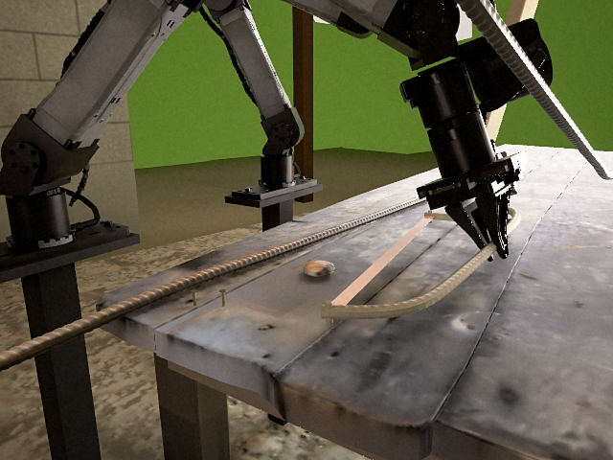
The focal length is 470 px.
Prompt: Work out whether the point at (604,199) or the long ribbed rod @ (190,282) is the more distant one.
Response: the point at (604,199)

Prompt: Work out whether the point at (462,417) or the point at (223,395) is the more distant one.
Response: the point at (223,395)

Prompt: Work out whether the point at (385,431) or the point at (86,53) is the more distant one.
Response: the point at (86,53)

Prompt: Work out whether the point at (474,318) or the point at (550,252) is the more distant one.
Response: the point at (550,252)

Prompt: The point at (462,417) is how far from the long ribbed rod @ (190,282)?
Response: 277mm

